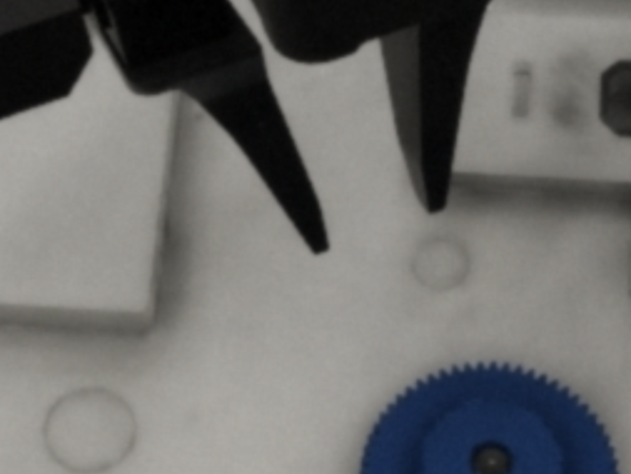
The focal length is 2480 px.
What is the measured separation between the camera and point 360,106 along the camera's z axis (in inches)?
26.12

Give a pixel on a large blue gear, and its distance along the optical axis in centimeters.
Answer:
(544, 447), 59.6 centimeters

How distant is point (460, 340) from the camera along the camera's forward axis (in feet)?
2.07

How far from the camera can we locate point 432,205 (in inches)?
22.98

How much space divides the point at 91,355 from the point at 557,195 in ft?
0.42

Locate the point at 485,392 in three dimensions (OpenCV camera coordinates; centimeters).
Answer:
(4.2, 3.9, 61.4)

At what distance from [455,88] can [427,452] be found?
0.09 m

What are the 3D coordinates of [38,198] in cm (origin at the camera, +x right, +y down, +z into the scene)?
(-7.1, -1.0, 63.7)

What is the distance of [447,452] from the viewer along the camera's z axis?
0.60 m

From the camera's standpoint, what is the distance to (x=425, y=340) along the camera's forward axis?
2.073ft

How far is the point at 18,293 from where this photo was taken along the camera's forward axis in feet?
2.05

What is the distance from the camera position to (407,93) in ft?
1.88

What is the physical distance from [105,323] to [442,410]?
89 mm

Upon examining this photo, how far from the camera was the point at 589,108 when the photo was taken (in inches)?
25.66

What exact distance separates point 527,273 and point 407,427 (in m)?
0.06
